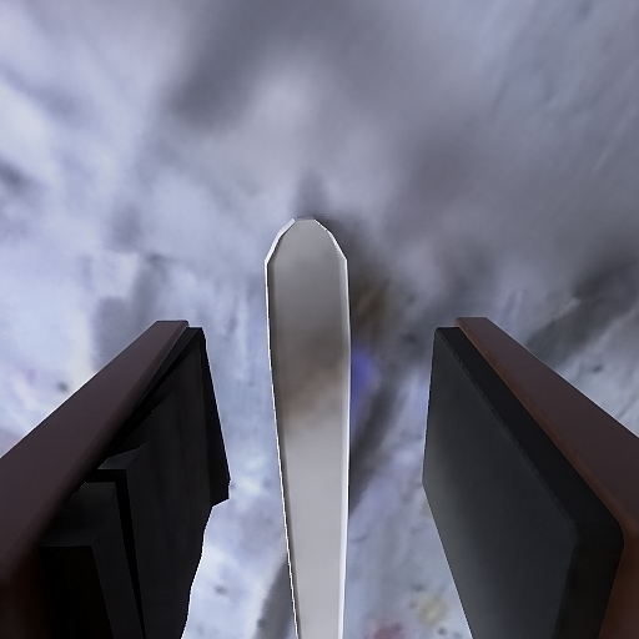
The depth at point [635, 622] is 2.8 cm.
The distance between the lens and point [305, 589] is 8.6 cm.
The spoon at pixel [321, 436] appears at a camera distance of 7.7 cm.
From the viewpoint of this photo, point [271, 281] is 6.9 cm away.
Along the camera's viewing axis, point [102, 526] is 3.0 cm out.
The range from the camera to point [313, 402] is 7.5 cm.
Seen from the camera, point [341, 575] lies at a depth of 8.7 cm.
